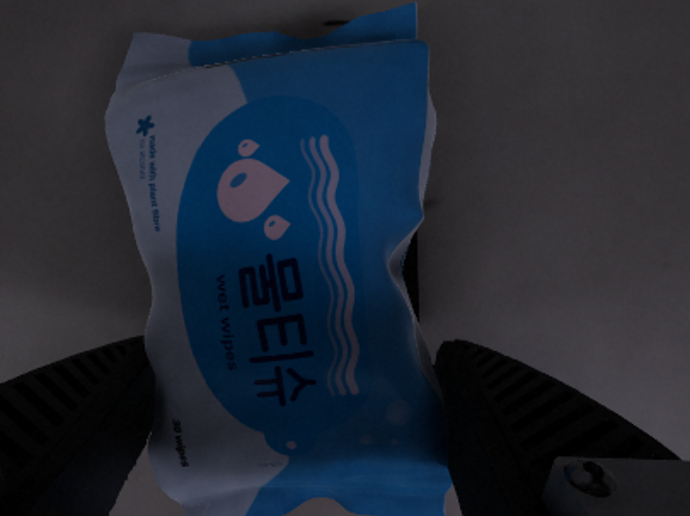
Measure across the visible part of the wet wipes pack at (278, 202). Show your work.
Physical size ≈ 12.8 cm
Opposite edges: (261, 32), (310, 498)
Apparent size = sqrt((310 - 261)^2 + (498 - 32)^2) = 469 px
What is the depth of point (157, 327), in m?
0.10
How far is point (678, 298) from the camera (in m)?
0.16
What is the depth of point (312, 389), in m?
0.09
